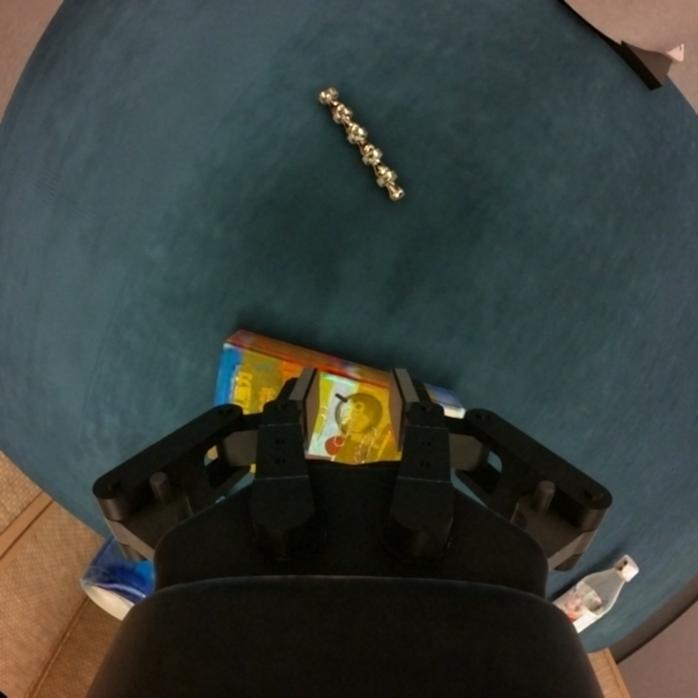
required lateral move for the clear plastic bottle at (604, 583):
Right
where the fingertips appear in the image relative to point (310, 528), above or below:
Above
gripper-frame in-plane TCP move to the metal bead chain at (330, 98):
Left: 14 mm, then up: 155 mm
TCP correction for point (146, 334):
Left: 150 mm, then up: 10 mm
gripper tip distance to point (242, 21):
254 mm
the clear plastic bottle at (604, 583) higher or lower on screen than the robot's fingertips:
Lower
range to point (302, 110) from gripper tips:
169 mm
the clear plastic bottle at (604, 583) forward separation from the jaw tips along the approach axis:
32 mm
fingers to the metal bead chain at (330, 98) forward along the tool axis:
56 mm
